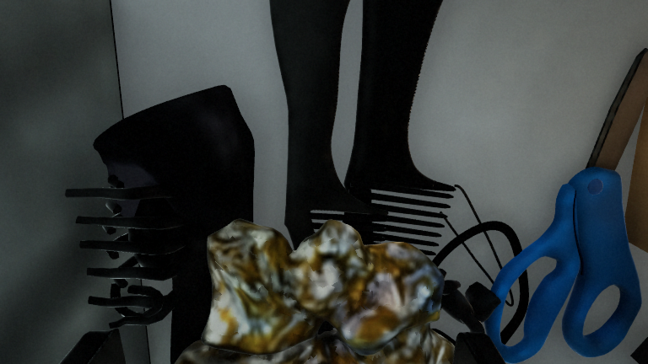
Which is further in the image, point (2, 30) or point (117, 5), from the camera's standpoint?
point (117, 5)

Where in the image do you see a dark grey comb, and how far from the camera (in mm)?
[304, 37], 130 mm

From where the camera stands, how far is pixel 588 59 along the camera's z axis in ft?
0.426

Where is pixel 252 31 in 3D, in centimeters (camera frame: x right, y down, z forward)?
(-2.9, -6.0, 13.9)

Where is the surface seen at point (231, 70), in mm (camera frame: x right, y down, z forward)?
(-38, -46, 144)

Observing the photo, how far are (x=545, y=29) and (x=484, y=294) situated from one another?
0.349 ft

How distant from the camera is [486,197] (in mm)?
148

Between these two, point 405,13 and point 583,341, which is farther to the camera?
point 583,341

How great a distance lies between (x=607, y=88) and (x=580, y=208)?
0.154 feet

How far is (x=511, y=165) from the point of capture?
14.3cm

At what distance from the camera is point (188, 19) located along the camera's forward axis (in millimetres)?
140

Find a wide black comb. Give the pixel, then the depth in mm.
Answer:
(382, 72), 131 mm

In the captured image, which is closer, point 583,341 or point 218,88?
point 218,88

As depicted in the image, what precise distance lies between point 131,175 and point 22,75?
1.76 inches

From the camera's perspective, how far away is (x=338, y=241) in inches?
4.68

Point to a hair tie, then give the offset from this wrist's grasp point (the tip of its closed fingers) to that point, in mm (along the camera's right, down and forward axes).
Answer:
(499, 227), offset (81, -22, 41)

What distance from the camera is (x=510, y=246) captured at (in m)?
0.153

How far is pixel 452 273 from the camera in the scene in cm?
16.0

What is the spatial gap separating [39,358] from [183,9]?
13.9 cm

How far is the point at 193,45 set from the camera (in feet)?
0.468
